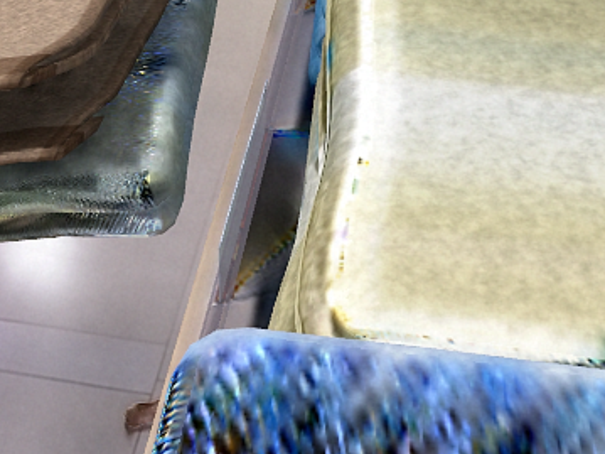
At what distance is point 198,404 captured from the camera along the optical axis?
0.562ft

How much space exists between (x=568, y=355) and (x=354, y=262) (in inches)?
2.21

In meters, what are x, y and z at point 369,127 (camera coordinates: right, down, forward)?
(0.020, -0.030, 0.251)

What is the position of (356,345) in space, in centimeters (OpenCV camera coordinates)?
(1.2, 2.6, 18.2)

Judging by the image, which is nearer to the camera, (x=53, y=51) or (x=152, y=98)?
(x=53, y=51)

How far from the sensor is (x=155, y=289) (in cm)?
206.3

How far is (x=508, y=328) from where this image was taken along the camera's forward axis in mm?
204

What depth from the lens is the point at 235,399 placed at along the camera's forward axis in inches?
6.78

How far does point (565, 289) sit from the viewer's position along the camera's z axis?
21.1 cm

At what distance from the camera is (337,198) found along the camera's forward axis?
0.765 ft

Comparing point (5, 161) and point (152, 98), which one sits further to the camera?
point (152, 98)

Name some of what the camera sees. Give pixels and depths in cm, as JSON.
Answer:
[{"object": "tan towel", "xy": [36, 19], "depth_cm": 31.3}]

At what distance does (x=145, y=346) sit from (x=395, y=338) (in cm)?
180.7

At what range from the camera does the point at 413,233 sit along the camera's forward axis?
224 millimetres

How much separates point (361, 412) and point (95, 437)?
1.73 meters

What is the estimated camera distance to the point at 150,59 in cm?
34.7

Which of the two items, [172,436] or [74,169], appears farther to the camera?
[74,169]

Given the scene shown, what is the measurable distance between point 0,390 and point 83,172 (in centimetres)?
170.1
